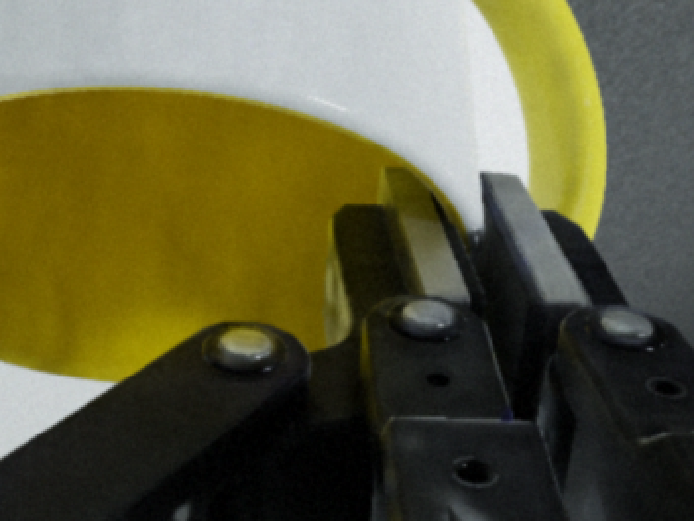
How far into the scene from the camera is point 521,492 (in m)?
0.094

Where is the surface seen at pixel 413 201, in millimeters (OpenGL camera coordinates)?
(8, 7, -154)

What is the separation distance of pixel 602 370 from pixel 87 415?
0.047 m

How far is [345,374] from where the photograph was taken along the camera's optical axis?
0.125m

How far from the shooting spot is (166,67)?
0.122 metres

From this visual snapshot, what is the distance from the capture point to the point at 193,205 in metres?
0.204

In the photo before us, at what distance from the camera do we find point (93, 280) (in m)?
0.195

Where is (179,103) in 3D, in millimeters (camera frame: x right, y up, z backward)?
(-28, 27, -213)

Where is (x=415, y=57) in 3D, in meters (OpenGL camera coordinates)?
(0.008, 0.022, -0.141)

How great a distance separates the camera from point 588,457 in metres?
0.121

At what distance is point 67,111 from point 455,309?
0.332 ft

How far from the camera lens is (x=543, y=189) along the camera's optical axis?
20.9 centimetres

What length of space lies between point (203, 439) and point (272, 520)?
0.058 feet

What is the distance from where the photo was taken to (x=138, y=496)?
99 mm

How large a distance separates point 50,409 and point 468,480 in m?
0.415

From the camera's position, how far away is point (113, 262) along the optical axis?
0.197 meters

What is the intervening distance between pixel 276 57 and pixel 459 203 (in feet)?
0.098
